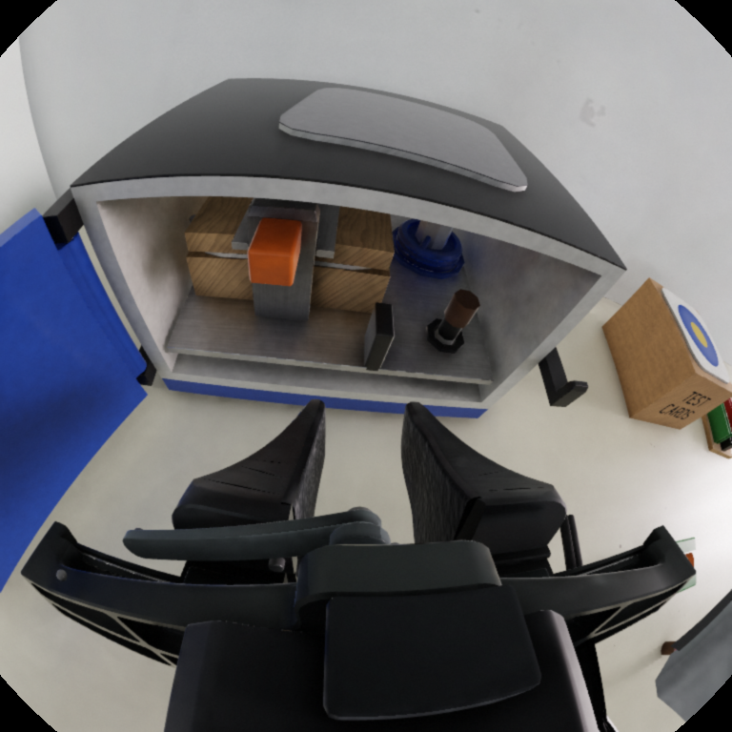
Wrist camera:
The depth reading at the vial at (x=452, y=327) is 200 mm.
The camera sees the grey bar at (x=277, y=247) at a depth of 126 mm.
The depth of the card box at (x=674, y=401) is 258 mm.
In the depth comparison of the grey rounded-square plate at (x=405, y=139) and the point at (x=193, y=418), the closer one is the grey rounded-square plate at (x=405, y=139).
